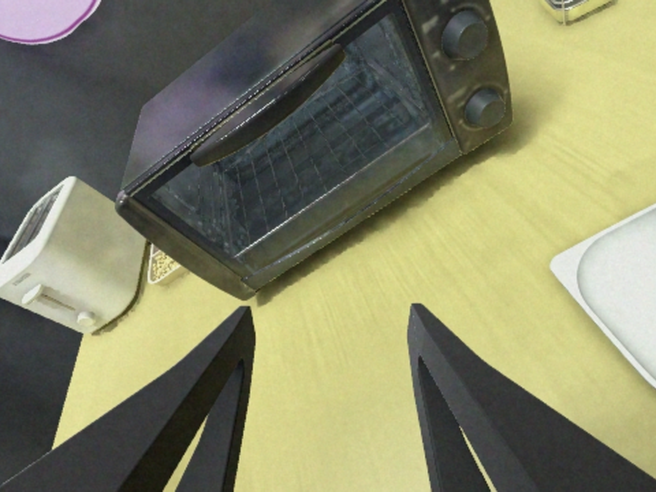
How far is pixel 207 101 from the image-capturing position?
359 mm

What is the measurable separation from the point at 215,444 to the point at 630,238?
331 mm

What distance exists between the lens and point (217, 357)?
0.263 ft

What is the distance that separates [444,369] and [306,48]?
0.30 m

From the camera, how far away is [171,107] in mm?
415

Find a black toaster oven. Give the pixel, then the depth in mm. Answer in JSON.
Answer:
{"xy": [394, 104], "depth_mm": 343}

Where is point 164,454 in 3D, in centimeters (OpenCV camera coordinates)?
(-2.5, 3.2, 5.8)

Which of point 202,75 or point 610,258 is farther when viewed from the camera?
point 202,75

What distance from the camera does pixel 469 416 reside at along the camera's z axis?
65 mm

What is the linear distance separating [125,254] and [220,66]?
0.41m

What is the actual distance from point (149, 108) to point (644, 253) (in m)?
0.52

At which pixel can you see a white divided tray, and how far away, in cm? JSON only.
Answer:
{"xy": [170, 276], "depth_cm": 60.1}

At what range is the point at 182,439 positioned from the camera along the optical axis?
0.06 m

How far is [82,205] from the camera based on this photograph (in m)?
0.64

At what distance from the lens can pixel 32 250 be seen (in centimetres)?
53.5

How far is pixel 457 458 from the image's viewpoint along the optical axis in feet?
0.29

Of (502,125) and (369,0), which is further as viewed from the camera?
(502,125)

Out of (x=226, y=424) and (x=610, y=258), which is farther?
(x=610, y=258)

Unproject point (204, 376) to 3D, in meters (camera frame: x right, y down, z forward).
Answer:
(-0.024, 0.025, 0.073)
